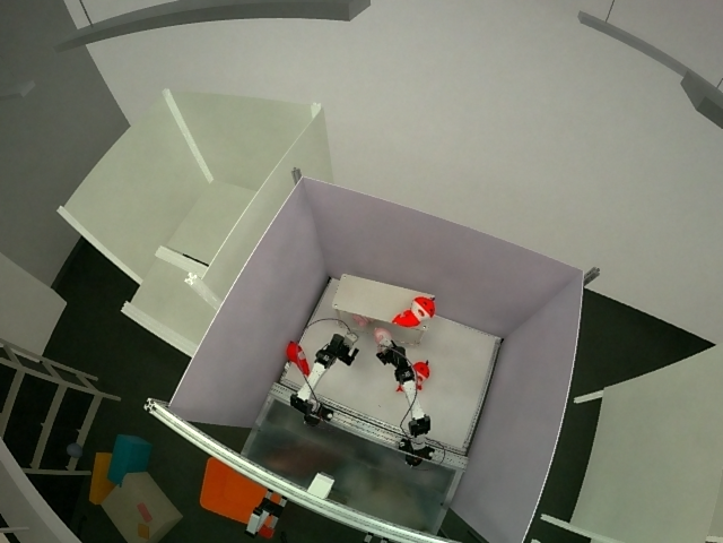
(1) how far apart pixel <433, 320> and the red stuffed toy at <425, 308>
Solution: 0.47 meters
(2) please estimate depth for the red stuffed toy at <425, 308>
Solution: 1.60 meters
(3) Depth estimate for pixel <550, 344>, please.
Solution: 1.23 meters
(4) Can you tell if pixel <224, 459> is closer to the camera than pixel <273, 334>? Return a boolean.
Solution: True
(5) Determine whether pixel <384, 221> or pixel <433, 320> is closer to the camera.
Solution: Pixel <384, 221>
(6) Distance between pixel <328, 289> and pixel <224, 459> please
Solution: 1.41 meters
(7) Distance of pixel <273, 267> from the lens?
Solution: 1.42 meters
